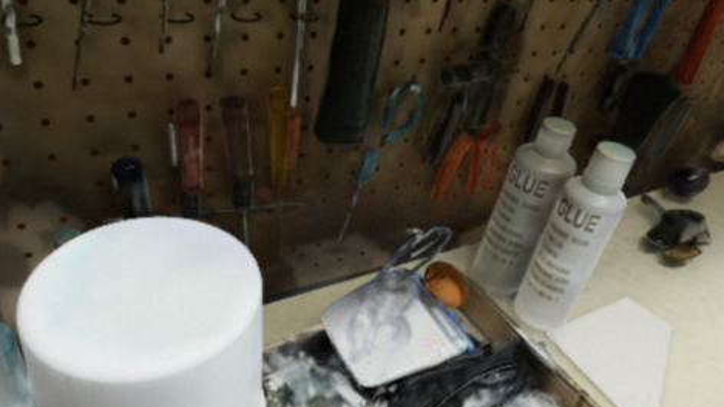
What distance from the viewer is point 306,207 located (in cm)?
50.0

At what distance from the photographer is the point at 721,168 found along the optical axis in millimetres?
861

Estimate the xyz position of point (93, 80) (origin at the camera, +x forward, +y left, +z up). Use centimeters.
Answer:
(35.5, 16.8, 7.7)

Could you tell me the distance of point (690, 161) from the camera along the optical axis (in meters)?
0.798

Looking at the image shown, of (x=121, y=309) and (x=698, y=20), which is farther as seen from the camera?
(x=698, y=20)

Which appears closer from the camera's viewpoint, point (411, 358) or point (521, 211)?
point (411, 358)

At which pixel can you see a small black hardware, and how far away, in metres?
(681, 233), 0.628 metres

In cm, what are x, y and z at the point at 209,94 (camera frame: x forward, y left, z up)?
(39.6, 10.7, 7.6)

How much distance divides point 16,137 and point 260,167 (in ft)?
0.546

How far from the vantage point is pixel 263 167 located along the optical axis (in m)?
0.454

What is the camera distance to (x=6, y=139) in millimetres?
351

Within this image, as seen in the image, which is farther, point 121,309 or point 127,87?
point 127,87

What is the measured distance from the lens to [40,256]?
0.407m

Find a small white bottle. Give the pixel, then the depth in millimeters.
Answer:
(584,232), 449 millimeters

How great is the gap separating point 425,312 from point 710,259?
0.397 meters

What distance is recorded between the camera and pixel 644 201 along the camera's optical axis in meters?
0.691

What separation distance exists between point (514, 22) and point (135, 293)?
433 millimetres

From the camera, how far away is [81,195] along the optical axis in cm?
39.5

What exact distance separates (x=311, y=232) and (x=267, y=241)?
4.2cm
